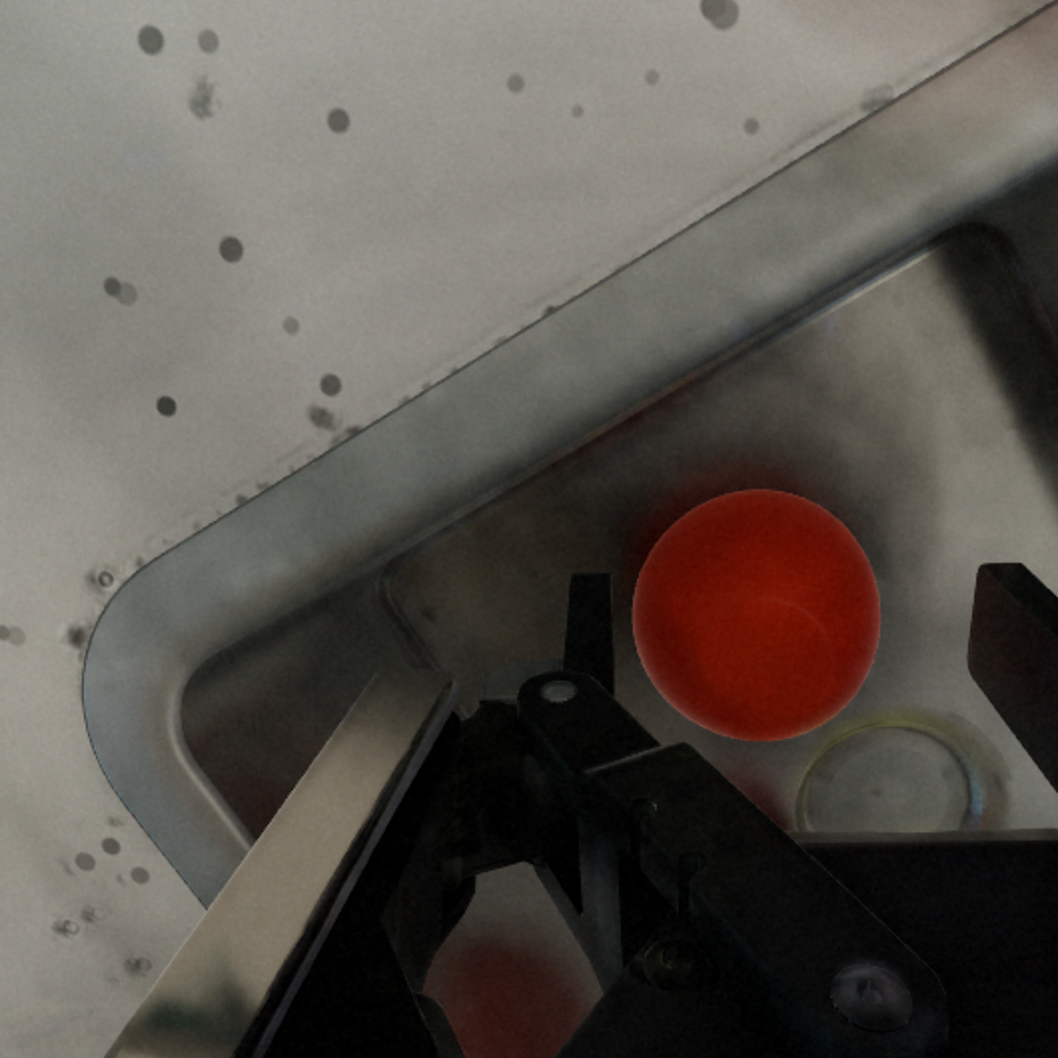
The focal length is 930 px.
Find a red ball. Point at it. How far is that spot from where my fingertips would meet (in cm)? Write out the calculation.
Where the fingertips would meet: pixel (786, 594), depth: about 16.9 cm
Red ball: pixel (779, 607), depth: about 15.7 cm
Ahead = object depth - fingertip depth = 15.7 - 16.9 = -1.2 cm
Right of the fingertips: about -0.4 cm
Down from the fingertips: about 0.2 cm
Distance = sqrt(ahead^2 + right^2 + down^2) = sqrt((-1.2)^2 + (-0.4)^2 + 0.2^2) = 1.3 cm
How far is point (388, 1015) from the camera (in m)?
0.08
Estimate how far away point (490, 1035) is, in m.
0.17
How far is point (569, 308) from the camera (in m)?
0.12
